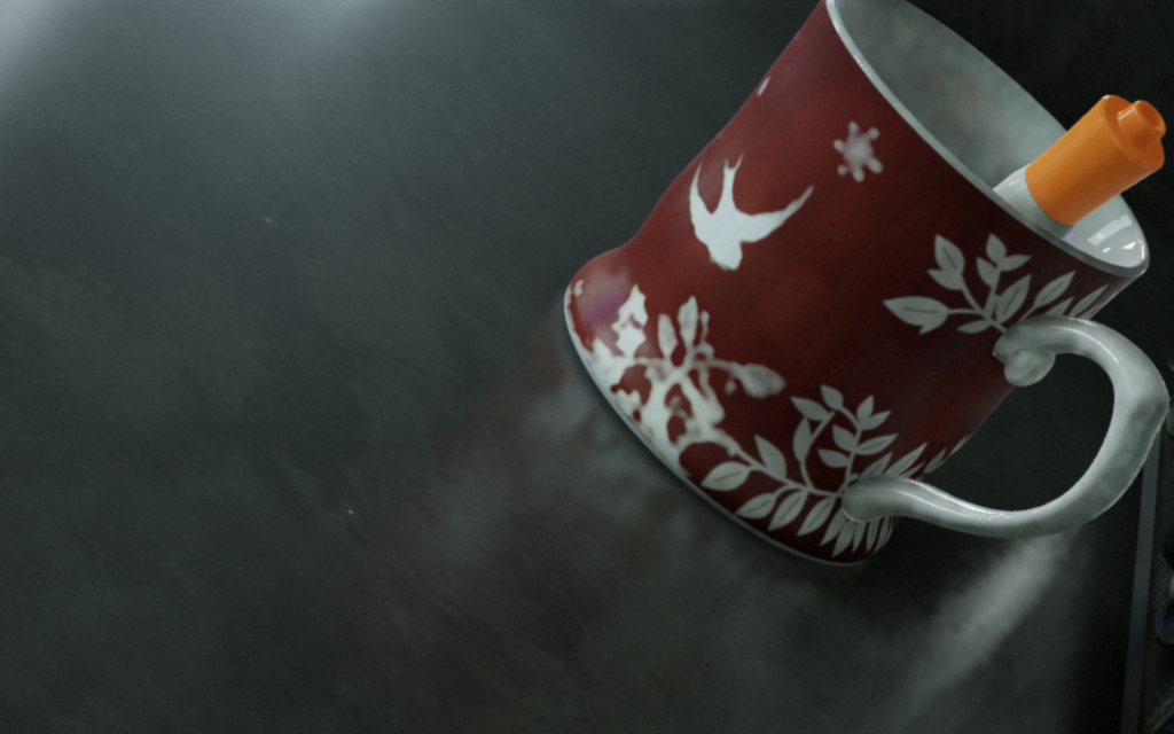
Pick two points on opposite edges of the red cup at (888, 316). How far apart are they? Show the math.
Physical size: about 11.7 cm
Opposite edges: (702, 150), (1105, 510)
Size in pixels = sqrt((1105 - 702)^2 + (510 - 150)^2) = 540 px
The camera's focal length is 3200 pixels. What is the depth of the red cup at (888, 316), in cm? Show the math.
Distance = focal length * physical size / size in pixels = 3200 * 11.7 / 540 = 69.3 cm
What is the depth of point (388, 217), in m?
0.69
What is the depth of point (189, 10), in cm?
69.9
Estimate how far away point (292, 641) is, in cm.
52.9
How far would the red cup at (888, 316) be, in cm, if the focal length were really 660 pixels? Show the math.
Distance = focal length * physical size / size in pixels = 660 * 11.7 / 540 = 14.3 cm
